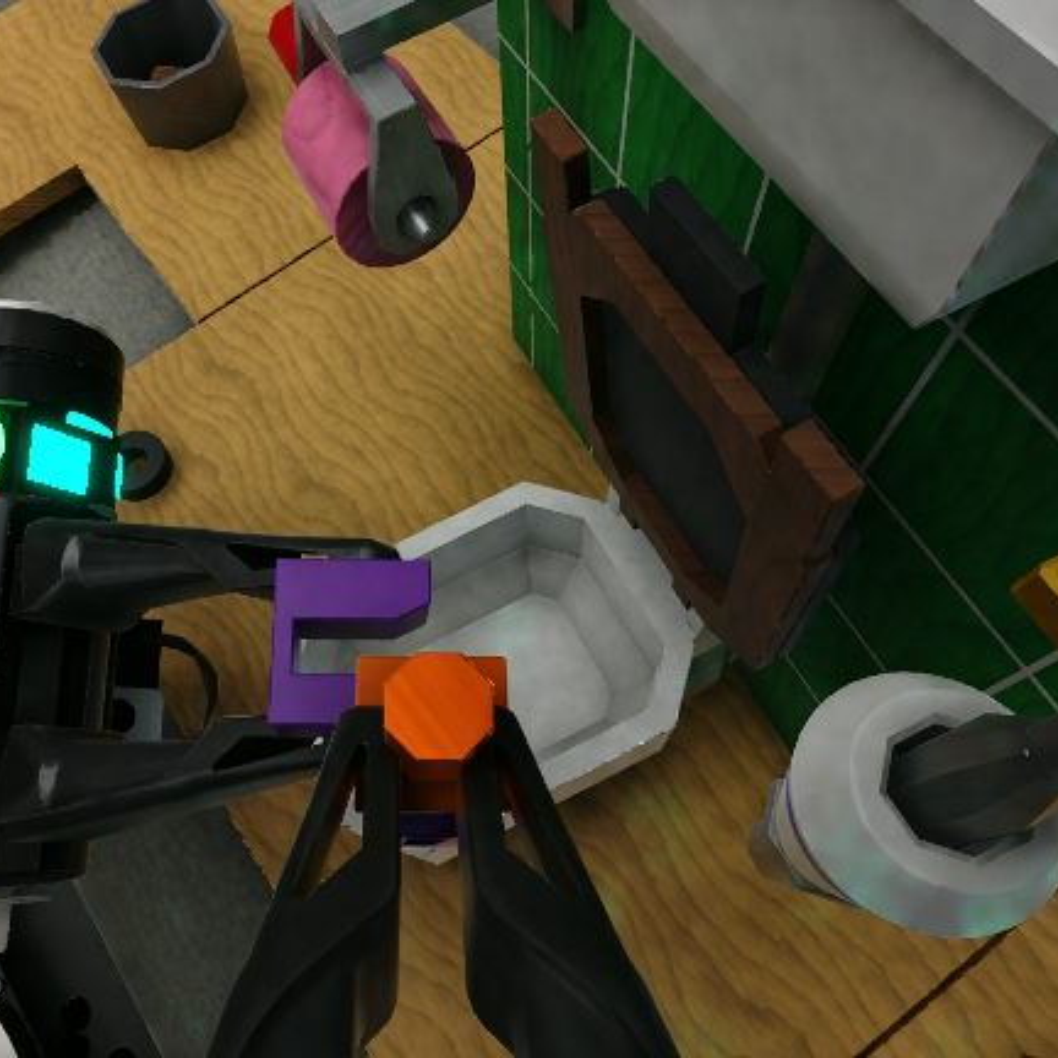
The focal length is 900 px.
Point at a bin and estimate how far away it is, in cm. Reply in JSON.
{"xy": [209, 37], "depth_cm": 37.8}
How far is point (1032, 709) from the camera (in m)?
0.14
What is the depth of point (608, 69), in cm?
16.9
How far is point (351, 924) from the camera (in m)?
0.07
